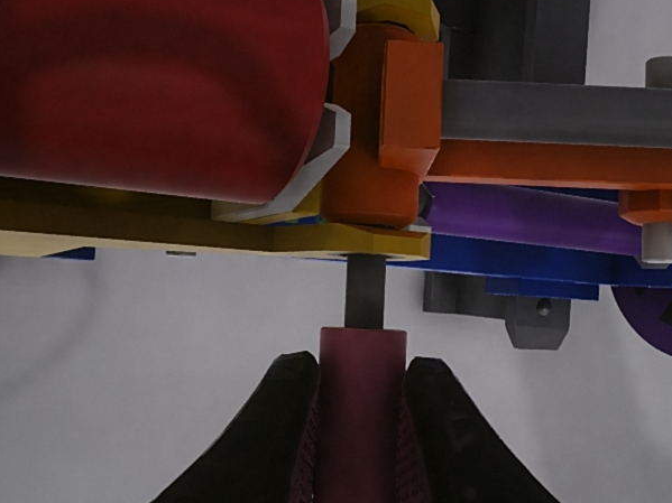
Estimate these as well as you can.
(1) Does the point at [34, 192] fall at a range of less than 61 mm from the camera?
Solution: nope
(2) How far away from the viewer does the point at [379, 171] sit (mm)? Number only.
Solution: 118
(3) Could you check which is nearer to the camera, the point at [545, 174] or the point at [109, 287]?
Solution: point at [545, 174]
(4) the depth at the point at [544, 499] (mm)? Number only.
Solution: 83
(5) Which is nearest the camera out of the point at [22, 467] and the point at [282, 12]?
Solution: point at [282, 12]
